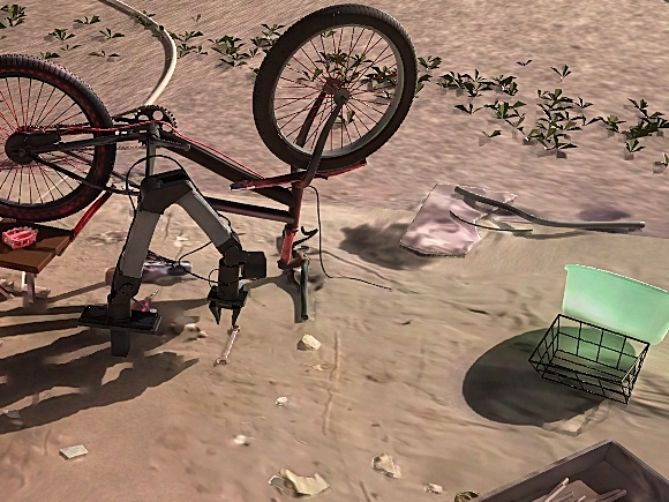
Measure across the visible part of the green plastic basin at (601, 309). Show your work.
Physical size ≈ 15.6 cm
Opposite edges: (606, 328), (623, 276)
Size in pixels = √((623 − 606)² + (328 − 276)²) = 55 px
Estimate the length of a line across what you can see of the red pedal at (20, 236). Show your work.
Physical size ≈ 9.5 cm
Opposite edges: (2, 240), (36, 234)
Size in pixels = √((36 − 2)² + (240 − 234)²) = 35 px
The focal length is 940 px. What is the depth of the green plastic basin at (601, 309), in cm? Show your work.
Distance = focal length × physical size / size in pixels = 940 × 15.6 / 55 = 266.6 cm
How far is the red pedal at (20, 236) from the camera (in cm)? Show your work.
Distance = focal length × physical size / size in pixels = 940 × 9.5 / 35 = 255.1 cm
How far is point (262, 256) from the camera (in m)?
2.516
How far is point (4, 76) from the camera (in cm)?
256.8
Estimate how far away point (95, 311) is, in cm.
254.4
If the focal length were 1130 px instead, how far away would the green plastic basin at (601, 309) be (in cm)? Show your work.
Distance = focal length × physical size / size in pixels = 1130 × 15.6 / 55 = 320.5 cm
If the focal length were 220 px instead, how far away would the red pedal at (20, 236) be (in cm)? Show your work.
Distance = focal length × physical size / size in pixels = 220 × 9.5 / 35 = 59.7 cm
